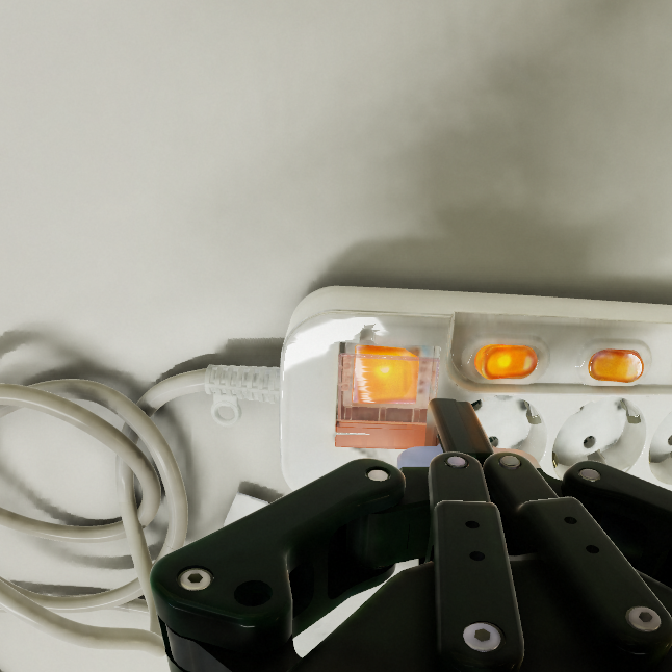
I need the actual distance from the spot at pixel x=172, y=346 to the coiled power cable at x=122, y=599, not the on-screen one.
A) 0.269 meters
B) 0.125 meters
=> B
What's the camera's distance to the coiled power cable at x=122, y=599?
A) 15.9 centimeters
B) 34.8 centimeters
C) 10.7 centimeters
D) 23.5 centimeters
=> D
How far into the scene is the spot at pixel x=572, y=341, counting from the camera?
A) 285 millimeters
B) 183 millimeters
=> B
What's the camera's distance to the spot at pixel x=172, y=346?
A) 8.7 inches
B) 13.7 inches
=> A
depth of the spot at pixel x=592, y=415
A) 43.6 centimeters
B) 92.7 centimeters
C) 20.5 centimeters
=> C
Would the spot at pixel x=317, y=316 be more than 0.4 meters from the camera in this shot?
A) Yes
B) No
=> B
